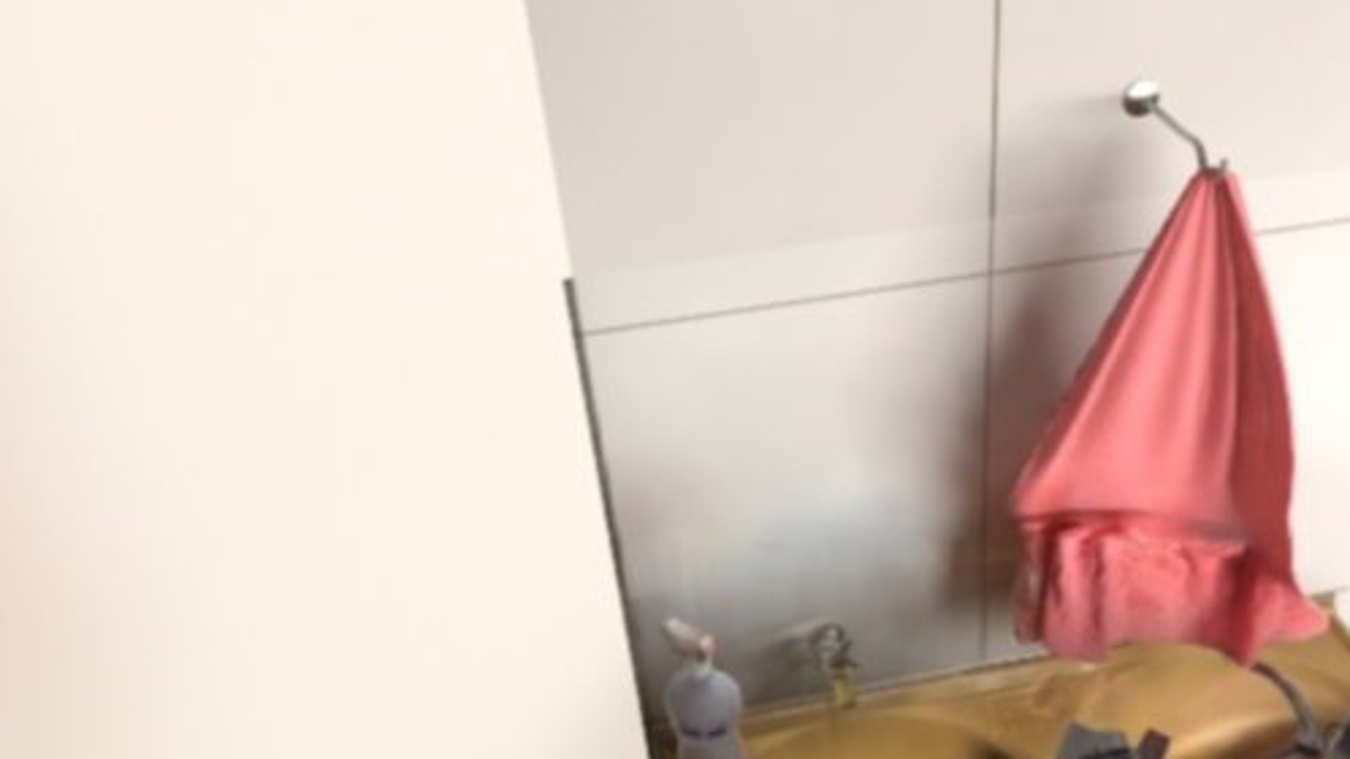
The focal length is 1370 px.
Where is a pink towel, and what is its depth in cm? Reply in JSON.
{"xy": [1204, 519], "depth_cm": 158.5}
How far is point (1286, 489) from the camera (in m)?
1.468
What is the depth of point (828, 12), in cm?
129.3
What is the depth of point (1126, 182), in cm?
147.2
